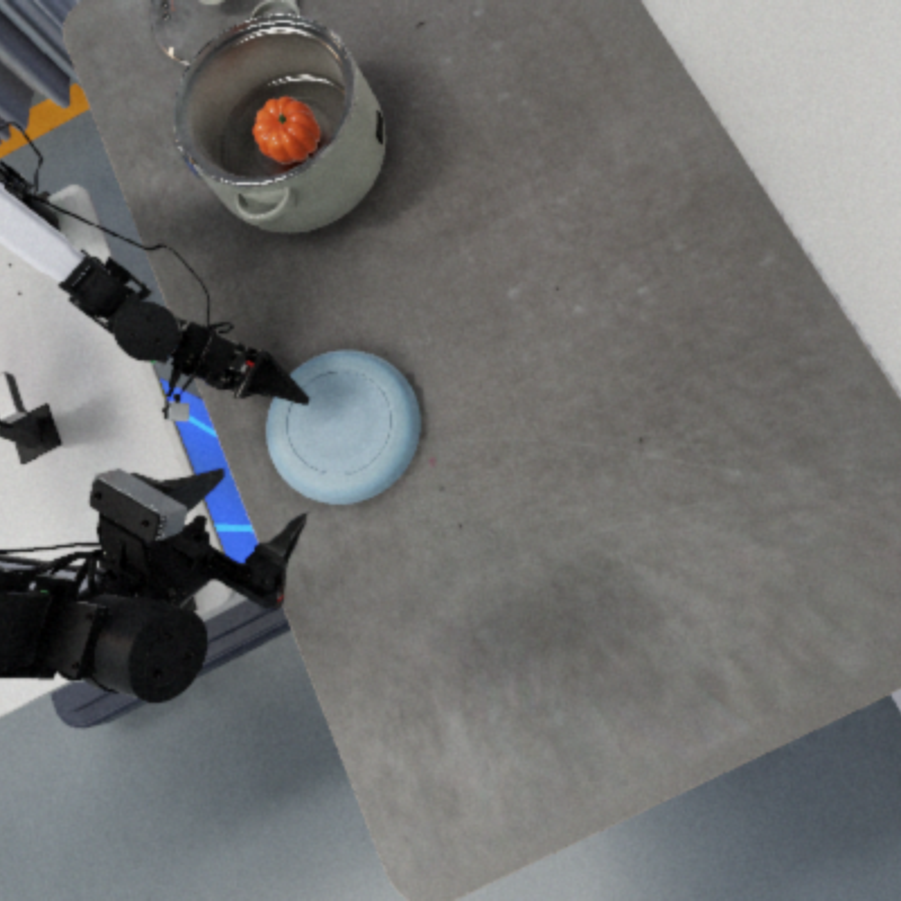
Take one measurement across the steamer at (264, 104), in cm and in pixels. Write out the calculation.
Real span ≈ 27.2 cm
Edge pixels: (205, 45), (360, 200)
Span in the image = √((360 - 205)² + (200 - 45)²) = 219 px
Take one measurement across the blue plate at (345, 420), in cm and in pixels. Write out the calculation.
Real span ≈ 19.1 cm
Edge pixels: (266, 427), (420, 427)
Span in the image = 420 - 266 = 154 px
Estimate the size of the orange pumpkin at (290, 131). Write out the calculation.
Real span ≈ 8.2 cm
Edge pixels: (257, 115), (317, 145)
Span in the image = √((317 - 257)² + (145 - 115)²) = 67 px
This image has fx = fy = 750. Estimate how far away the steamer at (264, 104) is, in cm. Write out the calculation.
Distance from the camera = focal length × real span / span in the image = 750 × 27.2 / 219 = 93.2 cm
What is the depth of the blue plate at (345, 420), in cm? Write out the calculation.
Distance from the camera = focal length × real span / span in the image = 750 × 19.1 / 154 = 93.0 cm
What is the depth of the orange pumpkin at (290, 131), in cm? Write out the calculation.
Distance from the camera = focal length × real span / span in the image = 750 × 8.2 / 67 = 91.8 cm
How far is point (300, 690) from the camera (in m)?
1.656
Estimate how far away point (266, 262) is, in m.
1.021
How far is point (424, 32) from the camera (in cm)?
105.6
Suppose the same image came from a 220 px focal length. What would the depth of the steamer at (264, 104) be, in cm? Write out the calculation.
Distance from the camera = focal length × real span / span in the image = 220 × 27.2 / 219 = 27.3 cm
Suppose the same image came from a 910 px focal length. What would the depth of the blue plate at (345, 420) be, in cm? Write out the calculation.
Distance from the camera = focal length × real span / span in the image = 910 × 19.1 / 154 = 112.9 cm
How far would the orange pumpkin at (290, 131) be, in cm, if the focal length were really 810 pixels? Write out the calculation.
Distance from the camera = focal length × real span / span in the image = 810 × 8.2 / 67 = 99.1 cm
